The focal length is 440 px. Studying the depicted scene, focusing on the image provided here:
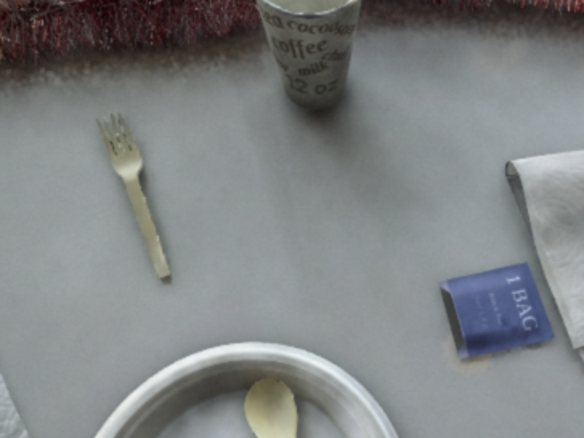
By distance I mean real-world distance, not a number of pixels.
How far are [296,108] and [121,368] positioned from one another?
26.3cm

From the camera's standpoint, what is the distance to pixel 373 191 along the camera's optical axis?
14.92 inches

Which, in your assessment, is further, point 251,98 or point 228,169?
point 251,98

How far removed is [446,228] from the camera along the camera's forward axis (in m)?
0.357

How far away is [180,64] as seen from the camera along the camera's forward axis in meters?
0.455

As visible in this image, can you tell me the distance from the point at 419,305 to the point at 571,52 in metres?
0.313

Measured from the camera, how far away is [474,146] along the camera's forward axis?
15.27 inches

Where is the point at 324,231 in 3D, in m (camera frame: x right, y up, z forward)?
(0.032, -0.014, 0.368)

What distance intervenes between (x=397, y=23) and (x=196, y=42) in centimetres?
19.7

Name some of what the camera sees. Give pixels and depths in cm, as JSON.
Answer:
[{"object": "beige spoon", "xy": [278, 432], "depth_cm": 29.8}, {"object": "beige fork", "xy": [125, 167], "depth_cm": 40.6}, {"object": "blue packet", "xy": [511, 307], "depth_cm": 31.7}]

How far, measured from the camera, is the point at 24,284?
0.375 m

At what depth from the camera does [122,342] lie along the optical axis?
1.138ft

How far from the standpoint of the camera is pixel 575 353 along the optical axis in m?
0.301

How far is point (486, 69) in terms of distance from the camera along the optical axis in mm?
422

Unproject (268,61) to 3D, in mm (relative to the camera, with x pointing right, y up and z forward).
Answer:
(-14, 144, 448)

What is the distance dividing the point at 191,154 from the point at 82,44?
0.509ft
